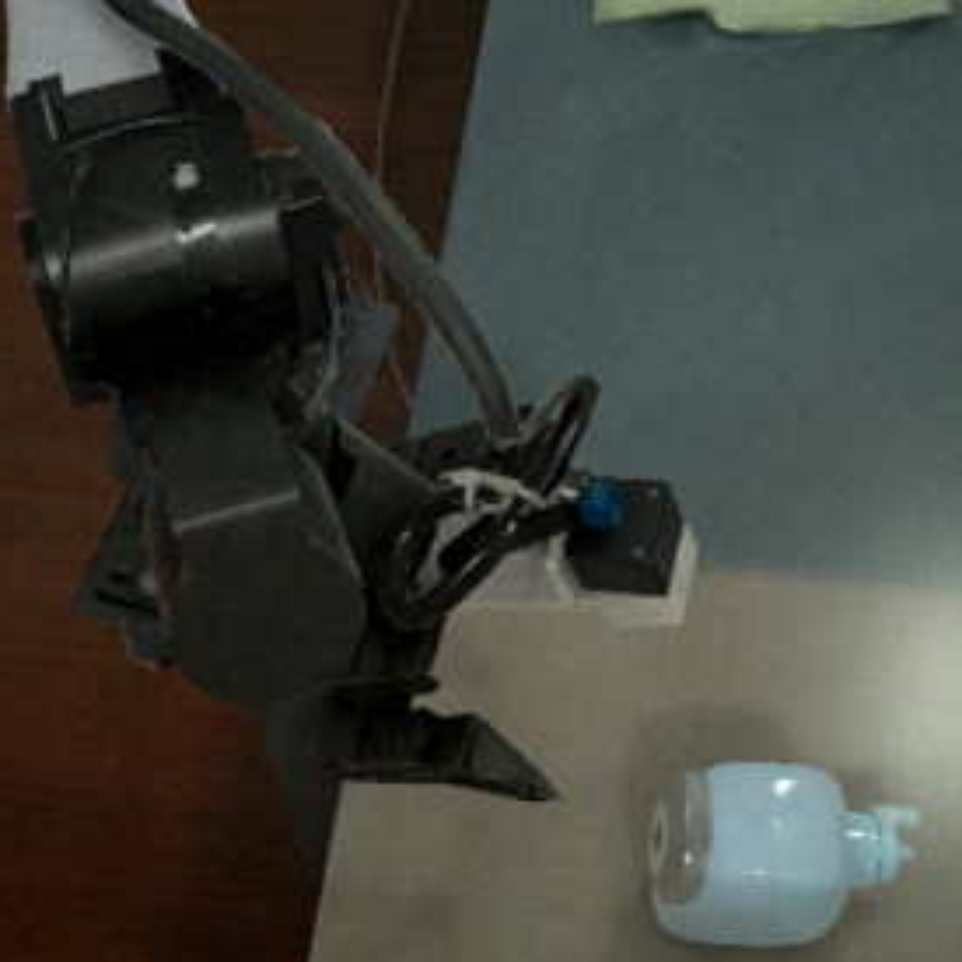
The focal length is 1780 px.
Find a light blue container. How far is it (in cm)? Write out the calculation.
Pixel: (711, 865)
Edges: (650, 855), (913, 855)
Apparent size = 913 − 650 = 263 px
Real size ≈ 10.7 cm
Distance = focal length × real size / apparent size = 1780 × 10.7 / 263 = 72.4 cm
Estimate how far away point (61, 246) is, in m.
0.501
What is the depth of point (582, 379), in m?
0.539
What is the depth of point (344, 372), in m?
0.956
